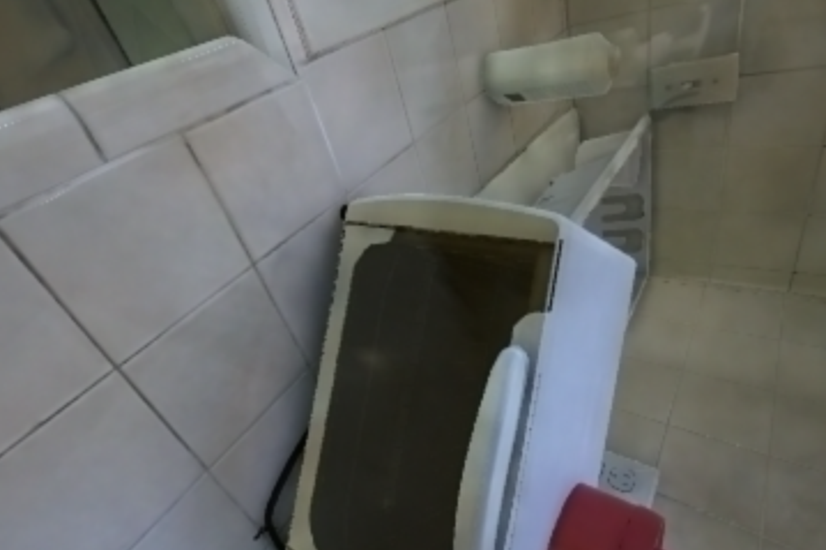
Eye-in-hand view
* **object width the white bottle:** 6.6 cm
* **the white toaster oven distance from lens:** 28.5 cm
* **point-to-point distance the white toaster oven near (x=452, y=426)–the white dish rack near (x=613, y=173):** 46.1 cm
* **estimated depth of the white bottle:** 47.9 cm
